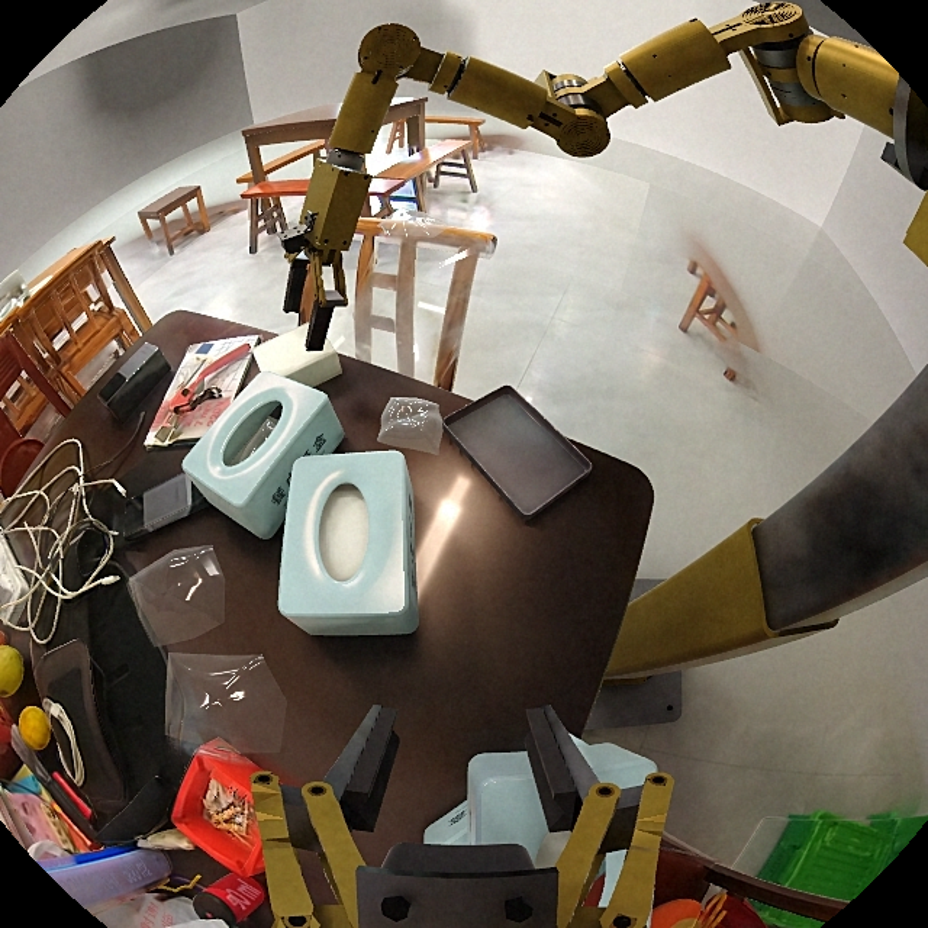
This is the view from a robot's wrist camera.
Prompt: my fingertips and the dark grey tray at (500, 434), less than 20 inches apart?
Response: yes

Prompt: How far are the fingers' ends from the light blue tissue box cover at (318, 611)?
Response: about 6.4 inches

Prompt: In the eye-in-hand camera, how far vertically is the clear plastic packaging at (224, 717) from the gripper's approach line?
Response: down by 3.5 inches

Prompt: Within 1.5 inches, is the end effector aimed at point (369, 605)?
Response: no

Prompt: How much reach is still needed along the approach axis to get level with the red square container at (184, 821)?
Response: about 2.3 inches

